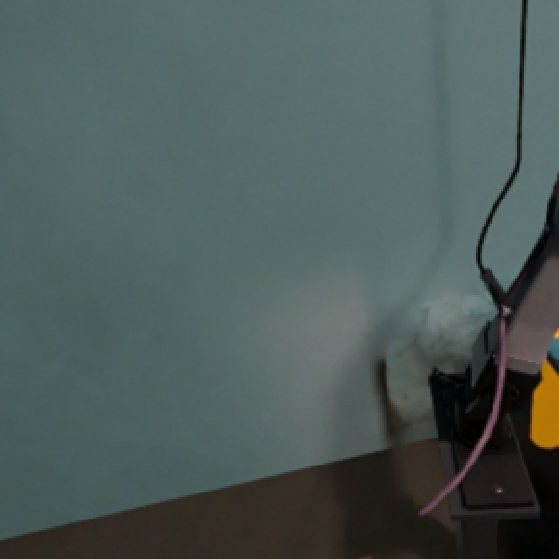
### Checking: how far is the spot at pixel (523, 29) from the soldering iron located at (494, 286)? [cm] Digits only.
33.4

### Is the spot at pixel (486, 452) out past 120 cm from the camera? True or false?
false

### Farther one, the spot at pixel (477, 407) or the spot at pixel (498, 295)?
spot at pixel (498, 295)

